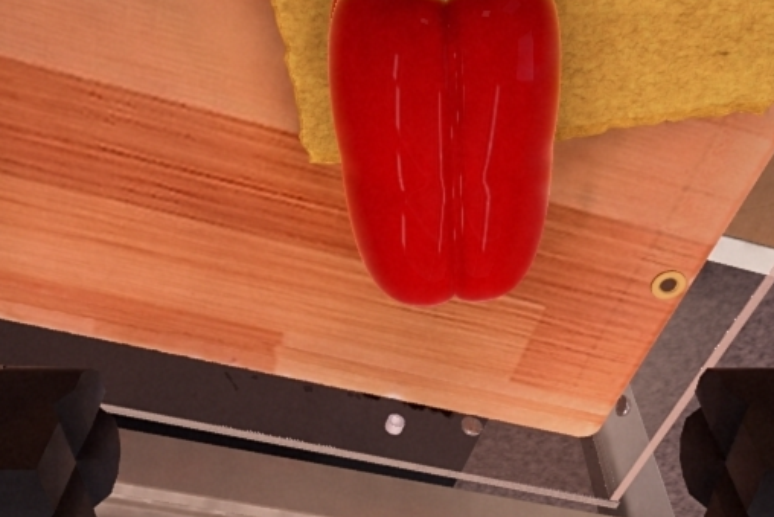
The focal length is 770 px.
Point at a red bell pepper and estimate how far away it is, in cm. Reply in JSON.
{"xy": [488, 22], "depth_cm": 12.6}
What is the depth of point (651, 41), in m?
0.165
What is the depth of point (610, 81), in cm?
17.0
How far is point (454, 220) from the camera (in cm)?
14.9
